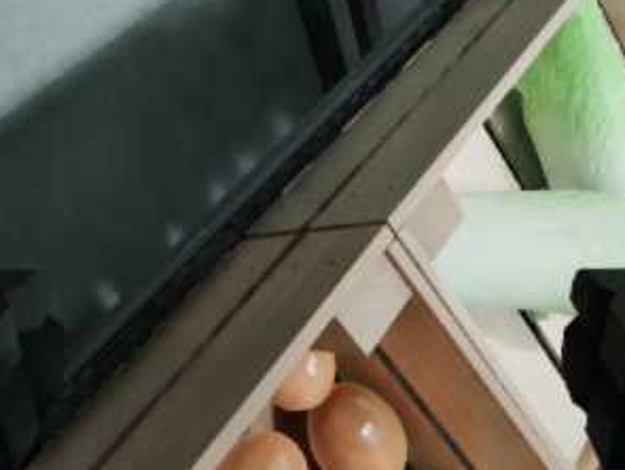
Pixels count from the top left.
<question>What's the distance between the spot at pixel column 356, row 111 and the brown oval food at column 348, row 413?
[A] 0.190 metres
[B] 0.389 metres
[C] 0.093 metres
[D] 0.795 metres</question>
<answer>[A]</answer>
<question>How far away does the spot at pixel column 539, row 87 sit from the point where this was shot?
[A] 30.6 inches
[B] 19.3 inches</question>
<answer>[B]</answer>
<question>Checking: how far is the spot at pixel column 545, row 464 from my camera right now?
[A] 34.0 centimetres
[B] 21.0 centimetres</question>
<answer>[A]</answer>
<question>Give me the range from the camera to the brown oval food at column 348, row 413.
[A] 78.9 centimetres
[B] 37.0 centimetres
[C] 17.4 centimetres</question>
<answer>[B]</answer>
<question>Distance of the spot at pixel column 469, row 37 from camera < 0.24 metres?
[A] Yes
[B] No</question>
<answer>[B]</answer>
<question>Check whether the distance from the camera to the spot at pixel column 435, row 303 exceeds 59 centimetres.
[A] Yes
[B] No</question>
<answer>[B]</answer>
